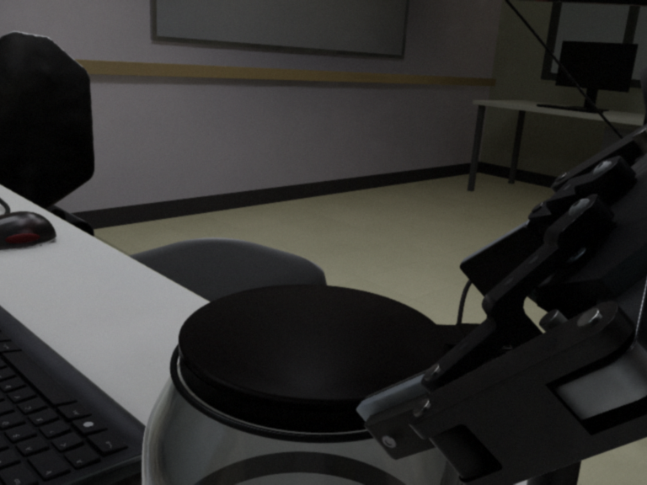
What's the camera's distance to pixel column 390, row 407 in centimeters? Answer: 18.9
What's the camera's distance to pixel column 57, row 71 in centimeters? Answer: 134.9
What's the camera's distance to pixel column 598, row 237 in centimeters? Answer: 16.0
What's the camera's distance to pixel column 41, row 160 in centimeters? Answer: 138.3
What's the camera's distance to pixel column 595, row 416 in centimeters? Answer: 12.9
